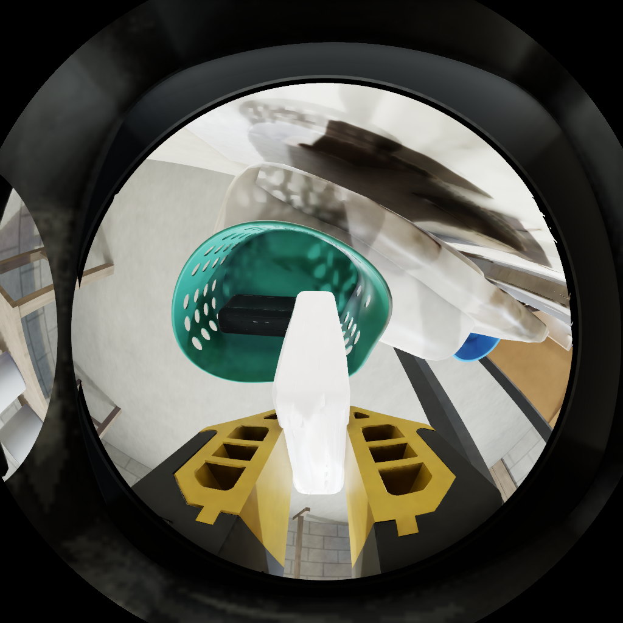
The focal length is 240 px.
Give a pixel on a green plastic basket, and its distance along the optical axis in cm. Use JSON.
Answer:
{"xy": [285, 266], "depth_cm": 28.9}

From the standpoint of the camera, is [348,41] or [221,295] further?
[221,295]

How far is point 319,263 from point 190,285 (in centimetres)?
15.0

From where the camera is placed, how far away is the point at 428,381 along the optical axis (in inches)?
17.48

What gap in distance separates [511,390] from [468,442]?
2.284ft

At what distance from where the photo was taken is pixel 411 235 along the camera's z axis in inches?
9.80

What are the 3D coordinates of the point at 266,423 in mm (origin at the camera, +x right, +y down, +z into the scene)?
(-15, 37, 73)

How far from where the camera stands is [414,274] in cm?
28.6

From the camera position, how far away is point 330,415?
0.064m

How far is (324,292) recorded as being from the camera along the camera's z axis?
13.4 centimetres

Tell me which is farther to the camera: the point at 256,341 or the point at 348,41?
the point at 256,341

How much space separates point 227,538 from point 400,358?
0.624 m

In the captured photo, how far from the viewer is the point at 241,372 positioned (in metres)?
0.243

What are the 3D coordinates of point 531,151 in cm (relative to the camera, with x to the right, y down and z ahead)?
(1.5, -1.1, 0.9)

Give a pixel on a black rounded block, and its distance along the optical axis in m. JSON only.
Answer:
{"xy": [275, 317], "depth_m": 0.247}

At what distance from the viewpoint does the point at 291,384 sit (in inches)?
2.58

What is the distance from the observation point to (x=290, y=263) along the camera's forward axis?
28.7 centimetres

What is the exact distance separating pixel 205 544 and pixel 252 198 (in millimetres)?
303

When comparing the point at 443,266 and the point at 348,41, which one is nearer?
the point at 348,41
